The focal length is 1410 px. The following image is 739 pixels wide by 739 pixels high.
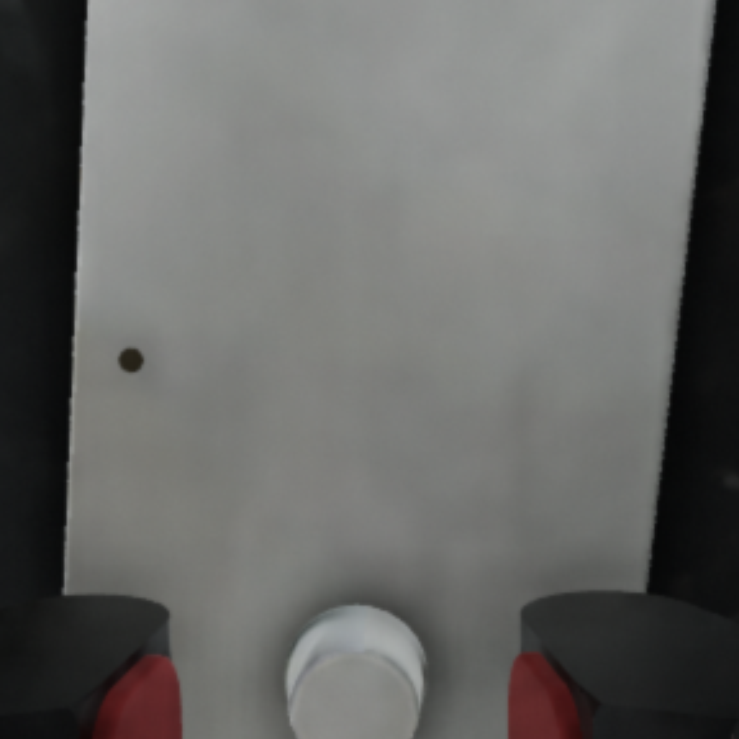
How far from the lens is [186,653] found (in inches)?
9.42

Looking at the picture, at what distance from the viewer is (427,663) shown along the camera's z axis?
0.785 ft

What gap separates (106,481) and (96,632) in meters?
0.055

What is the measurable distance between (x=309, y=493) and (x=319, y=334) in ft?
0.088

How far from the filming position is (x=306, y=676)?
8.68 inches

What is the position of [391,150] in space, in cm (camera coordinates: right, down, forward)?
(0.3, -3.5, 22.9)

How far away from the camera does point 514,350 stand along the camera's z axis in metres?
0.233

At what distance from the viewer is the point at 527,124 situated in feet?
0.750

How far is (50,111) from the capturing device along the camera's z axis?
0.247 meters

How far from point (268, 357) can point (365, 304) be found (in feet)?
0.060

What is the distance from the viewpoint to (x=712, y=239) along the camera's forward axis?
0.815 feet

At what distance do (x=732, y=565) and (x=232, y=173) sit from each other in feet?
0.373

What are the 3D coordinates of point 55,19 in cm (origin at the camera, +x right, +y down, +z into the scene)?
(-5.4, -5.9, 24.5)

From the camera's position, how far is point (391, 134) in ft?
0.751

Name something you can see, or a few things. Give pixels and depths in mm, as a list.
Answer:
- white bottle cap (339,688): 221 mm
